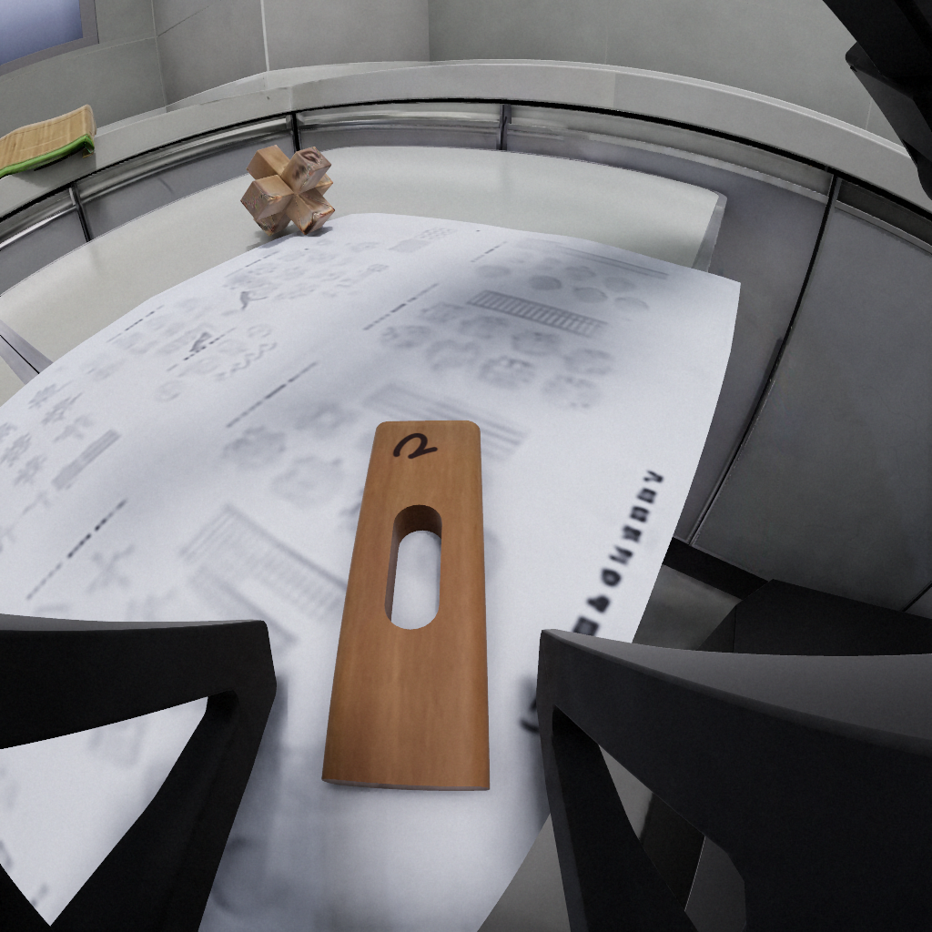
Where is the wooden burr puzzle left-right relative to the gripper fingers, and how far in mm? Maybe 107 mm to the left.
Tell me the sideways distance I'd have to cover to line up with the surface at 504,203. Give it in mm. About 40 mm to the right, I think.
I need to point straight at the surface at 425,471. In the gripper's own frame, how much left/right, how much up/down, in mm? To center the surface at 425,471 on the tool axis, the gripper moves 1 mm to the right and 27 mm up.
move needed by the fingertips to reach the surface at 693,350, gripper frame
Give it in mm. 100 mm to the right, 67 mm up and 104 mm forward to get there.
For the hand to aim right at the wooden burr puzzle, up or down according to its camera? Up, toward the wooden burr puzzle.
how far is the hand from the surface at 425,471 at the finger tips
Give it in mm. 51 mm.
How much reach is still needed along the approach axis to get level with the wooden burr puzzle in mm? Roughly 194 mm ahead of the tips.
